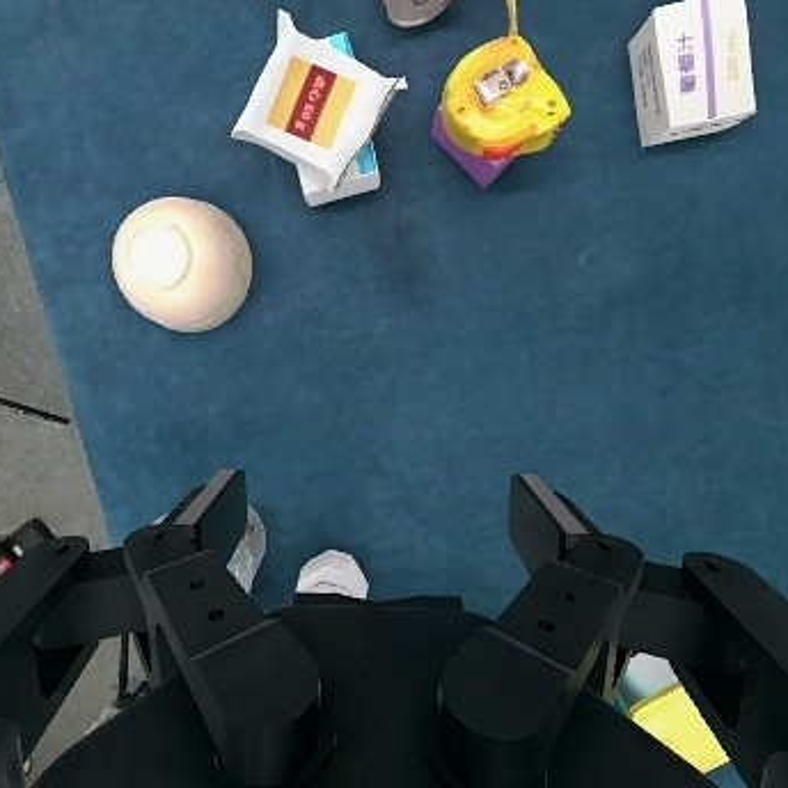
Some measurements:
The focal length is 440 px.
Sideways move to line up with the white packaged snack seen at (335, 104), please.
Left by 3.0 cm.
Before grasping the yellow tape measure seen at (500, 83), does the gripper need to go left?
No.
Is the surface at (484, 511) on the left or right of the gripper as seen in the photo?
Right.
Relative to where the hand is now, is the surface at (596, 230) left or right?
Right.
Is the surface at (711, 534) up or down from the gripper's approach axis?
Down.
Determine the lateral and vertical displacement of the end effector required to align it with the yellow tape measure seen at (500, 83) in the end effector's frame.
Right by 8.0 cm; up by 20.1 cm.
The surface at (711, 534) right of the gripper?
Yes.
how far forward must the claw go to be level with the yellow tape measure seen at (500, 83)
Around 18.4 cm.
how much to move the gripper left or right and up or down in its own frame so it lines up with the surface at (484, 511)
Right by 10.0 cm; down by 13.0 cm.
